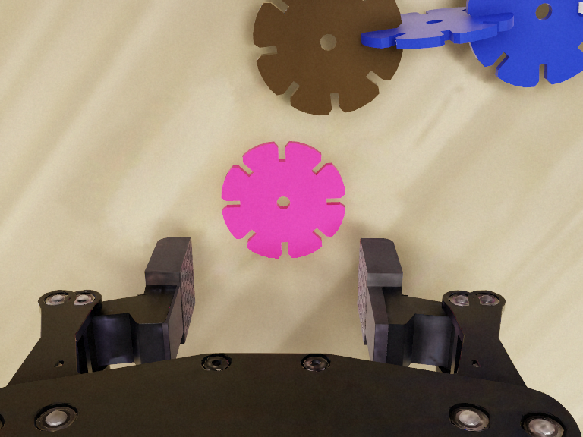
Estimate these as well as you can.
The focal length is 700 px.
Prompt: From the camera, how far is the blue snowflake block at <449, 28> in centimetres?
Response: Looks like 14.1 centimeters.

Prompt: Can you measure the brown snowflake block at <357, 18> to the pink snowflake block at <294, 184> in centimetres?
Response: It's about 4.7 centimeters.

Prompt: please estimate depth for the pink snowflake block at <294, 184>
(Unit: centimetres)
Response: The pink snowflake block at <294, 184> sits about 17.9 centimeters away.

